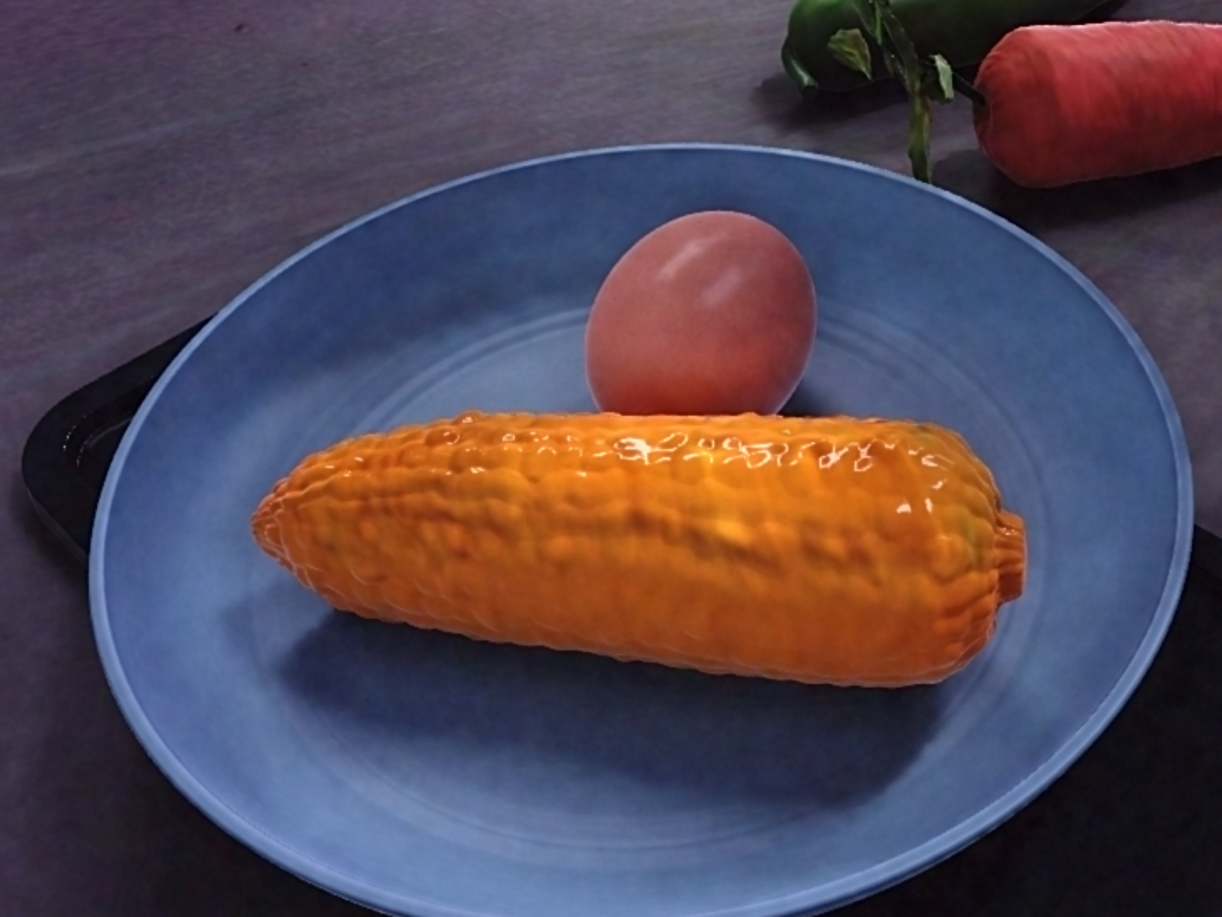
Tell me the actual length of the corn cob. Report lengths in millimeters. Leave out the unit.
133

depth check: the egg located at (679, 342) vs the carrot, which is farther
carrot

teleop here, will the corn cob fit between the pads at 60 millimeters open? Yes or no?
Yes.

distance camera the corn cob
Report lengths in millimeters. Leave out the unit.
233

